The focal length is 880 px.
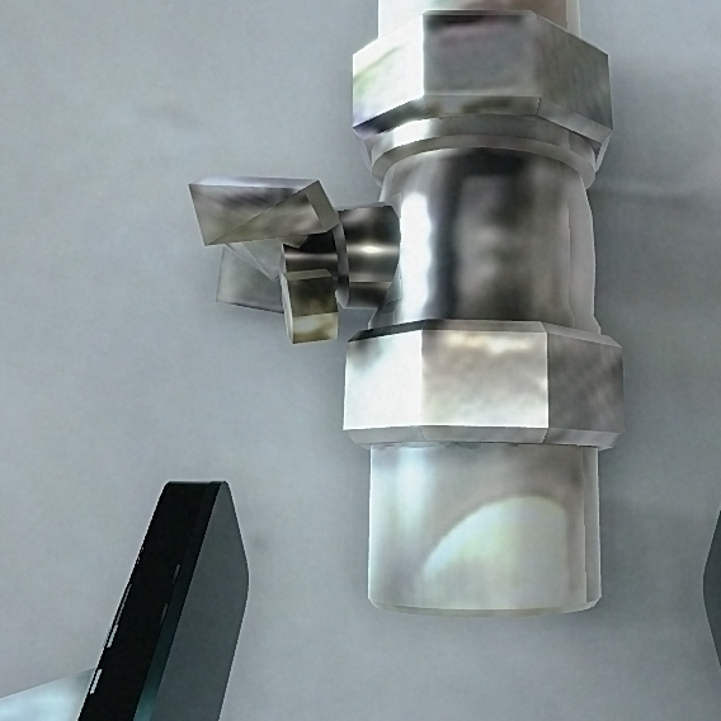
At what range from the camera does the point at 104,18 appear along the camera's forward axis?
0.170 metres

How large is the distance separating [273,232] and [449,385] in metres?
0.029

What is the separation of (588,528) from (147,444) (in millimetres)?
77

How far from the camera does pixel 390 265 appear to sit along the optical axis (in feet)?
0.395

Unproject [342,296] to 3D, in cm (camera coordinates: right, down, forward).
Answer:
(-0.2, -0.9, 12.5)

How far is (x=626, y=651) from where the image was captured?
0.450ft

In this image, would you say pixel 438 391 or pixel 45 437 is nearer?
pixel 438 391

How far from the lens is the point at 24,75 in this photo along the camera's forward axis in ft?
0.557

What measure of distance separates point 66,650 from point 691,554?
102 millimetres

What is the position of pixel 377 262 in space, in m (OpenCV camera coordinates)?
(0.003, -0.014, 0.120)

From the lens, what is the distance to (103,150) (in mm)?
165

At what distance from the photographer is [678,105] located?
15.3cm

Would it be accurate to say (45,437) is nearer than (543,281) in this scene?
No

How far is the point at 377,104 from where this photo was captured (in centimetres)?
12.5

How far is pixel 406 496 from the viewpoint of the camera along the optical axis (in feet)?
0.373

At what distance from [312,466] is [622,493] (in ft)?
0.170
